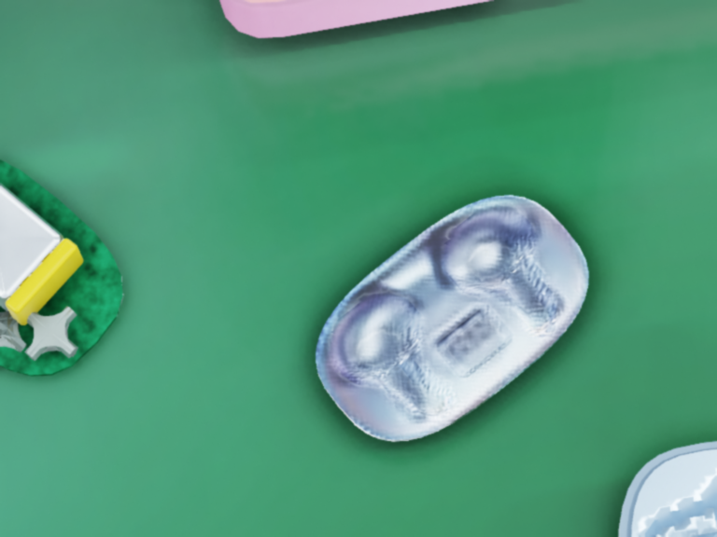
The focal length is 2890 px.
The range from the camera to the point at (112,15) is 62.6cm.
The range from the camera to the point at (303,434) is 59.9cm.
The range from the camera to the point at (552,148) is 61.4cm.
